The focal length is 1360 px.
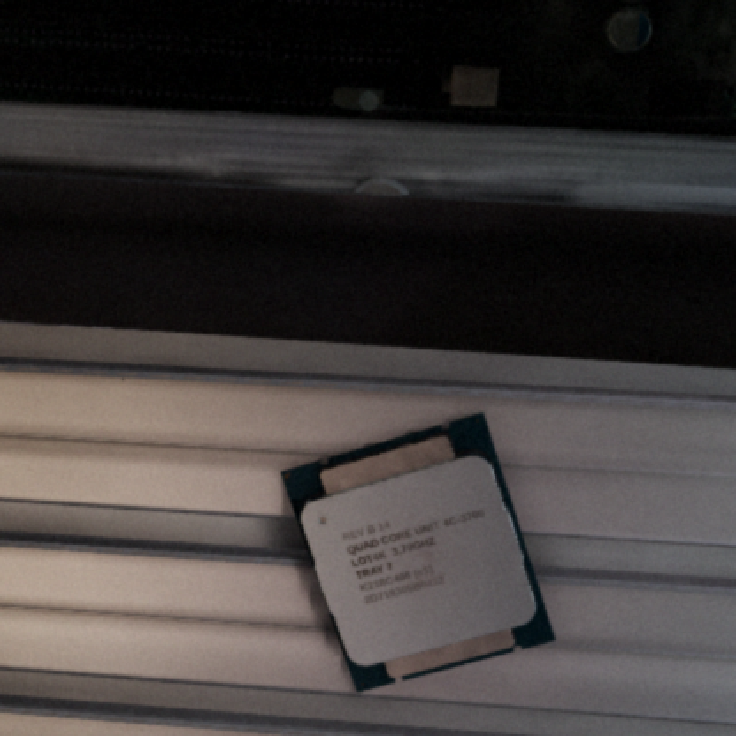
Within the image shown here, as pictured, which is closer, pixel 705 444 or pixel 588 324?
pixel 588 324

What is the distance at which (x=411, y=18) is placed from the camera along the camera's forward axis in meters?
0.242

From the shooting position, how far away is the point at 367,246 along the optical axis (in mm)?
106

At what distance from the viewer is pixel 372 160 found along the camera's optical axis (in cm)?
10.8

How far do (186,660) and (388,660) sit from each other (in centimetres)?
4.6

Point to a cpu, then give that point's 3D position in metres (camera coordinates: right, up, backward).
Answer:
(471, 595), at (0.022, -0.048, -0.289)

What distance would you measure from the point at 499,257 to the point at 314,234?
1.4 cm

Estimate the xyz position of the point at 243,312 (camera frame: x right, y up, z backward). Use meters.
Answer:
(-0.010, 0.004, -0.107)

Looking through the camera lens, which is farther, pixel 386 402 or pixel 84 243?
pixel 386 402

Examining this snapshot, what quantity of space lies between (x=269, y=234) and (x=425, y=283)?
0.013m

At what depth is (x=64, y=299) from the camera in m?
0.108

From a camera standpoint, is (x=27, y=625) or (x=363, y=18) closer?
(x=363, y=18)

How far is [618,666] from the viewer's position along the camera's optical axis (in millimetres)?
295

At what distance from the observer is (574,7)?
247 millimetres

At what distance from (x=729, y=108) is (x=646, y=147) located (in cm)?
15.2

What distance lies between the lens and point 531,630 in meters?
0.293

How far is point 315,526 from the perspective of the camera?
28.8 cm

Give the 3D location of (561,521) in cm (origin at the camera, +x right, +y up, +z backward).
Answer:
(4.1, -3.2, -28.9)
